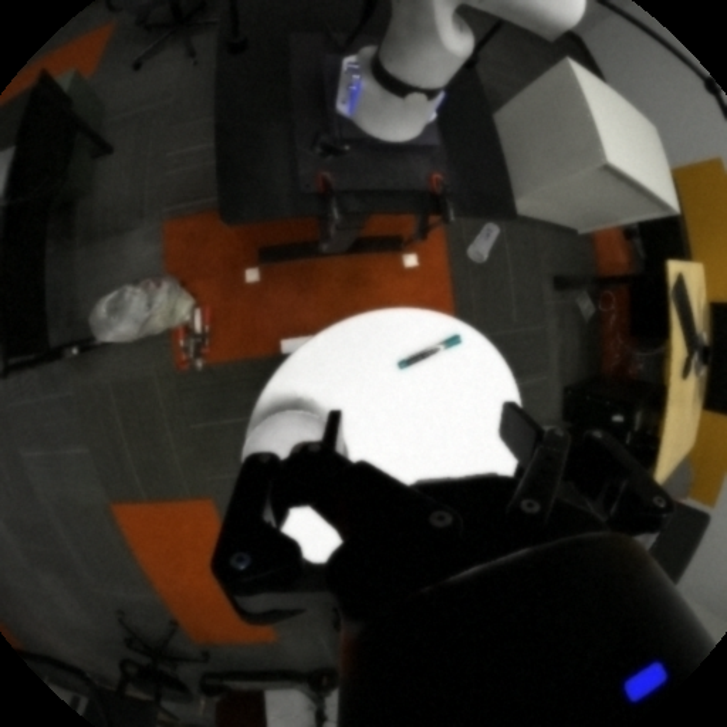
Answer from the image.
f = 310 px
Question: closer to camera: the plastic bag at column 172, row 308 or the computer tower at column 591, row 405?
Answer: plastic bag

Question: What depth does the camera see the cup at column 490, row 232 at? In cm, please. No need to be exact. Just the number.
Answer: 128

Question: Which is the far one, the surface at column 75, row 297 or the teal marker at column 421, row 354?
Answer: surface at column 75, row 297

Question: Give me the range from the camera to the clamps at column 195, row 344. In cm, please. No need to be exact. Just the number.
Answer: 104

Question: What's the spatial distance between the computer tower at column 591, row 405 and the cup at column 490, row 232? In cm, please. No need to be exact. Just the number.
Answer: 109

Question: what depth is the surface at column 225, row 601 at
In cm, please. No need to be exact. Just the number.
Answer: 127

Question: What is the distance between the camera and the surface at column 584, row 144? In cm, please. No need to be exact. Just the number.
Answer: 69

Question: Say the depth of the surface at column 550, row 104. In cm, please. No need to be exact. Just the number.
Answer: 76

